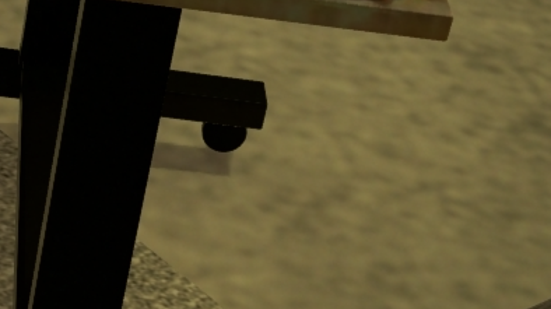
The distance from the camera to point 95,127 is 6.5 feet.
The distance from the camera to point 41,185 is 8.7 feet.
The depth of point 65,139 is 6.5 feet.
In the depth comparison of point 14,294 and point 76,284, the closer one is point 76,284.
